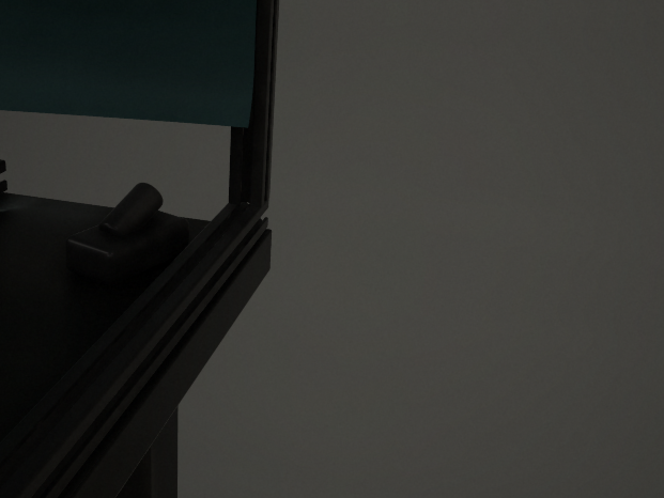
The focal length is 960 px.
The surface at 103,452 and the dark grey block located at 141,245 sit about 159 millimeters from each other.
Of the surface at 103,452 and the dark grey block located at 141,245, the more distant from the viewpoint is the dark grey block located at 141,245.
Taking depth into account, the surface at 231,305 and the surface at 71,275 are 84 millimeters apart.
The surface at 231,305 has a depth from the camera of 507 millimeters.
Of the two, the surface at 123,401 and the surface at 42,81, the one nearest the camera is the surface at 123,401.
